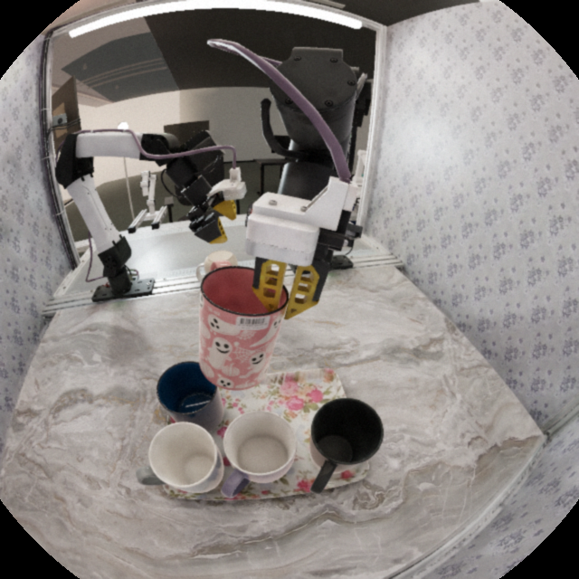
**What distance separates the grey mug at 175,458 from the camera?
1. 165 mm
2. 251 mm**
2

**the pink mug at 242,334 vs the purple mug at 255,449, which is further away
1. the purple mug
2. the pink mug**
1

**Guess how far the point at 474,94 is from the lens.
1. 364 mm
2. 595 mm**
1

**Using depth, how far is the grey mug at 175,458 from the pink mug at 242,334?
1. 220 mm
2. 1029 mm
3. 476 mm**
1

